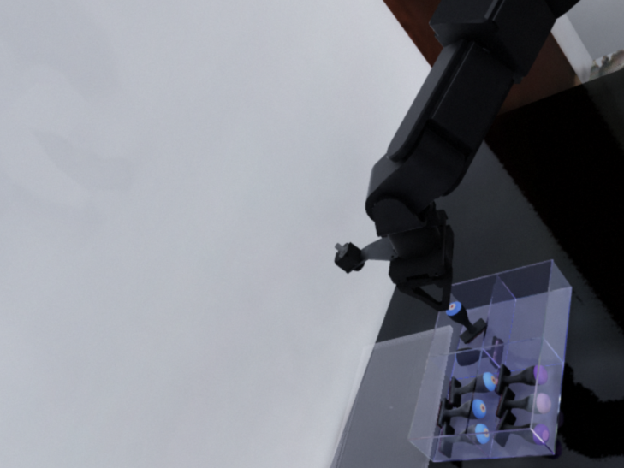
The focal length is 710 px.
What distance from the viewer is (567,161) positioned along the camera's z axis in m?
1.07

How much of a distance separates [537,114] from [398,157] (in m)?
0.56

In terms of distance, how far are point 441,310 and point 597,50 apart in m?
1.50

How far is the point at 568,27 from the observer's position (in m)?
2.04

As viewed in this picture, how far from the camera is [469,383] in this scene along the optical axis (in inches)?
34.17

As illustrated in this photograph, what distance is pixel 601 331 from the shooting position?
2.690ft

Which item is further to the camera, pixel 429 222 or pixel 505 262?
pixel 505 262

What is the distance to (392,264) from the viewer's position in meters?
0.84

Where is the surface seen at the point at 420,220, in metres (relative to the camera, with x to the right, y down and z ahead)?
(0.122, -0.015, 0.801)

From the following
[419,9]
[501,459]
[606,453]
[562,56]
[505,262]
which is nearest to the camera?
[606,453]

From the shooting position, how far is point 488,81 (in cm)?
76.7

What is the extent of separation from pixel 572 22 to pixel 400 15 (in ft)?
2.91

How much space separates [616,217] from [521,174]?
22.0 cm

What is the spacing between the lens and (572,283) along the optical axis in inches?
35.42

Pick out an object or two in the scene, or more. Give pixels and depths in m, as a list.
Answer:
- black stamp [461, 316]: 0.914 m

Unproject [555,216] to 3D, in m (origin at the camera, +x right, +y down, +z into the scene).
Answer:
(0.343, -0.024, 1.006)

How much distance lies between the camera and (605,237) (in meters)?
0.92

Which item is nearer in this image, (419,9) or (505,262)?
(505,262)
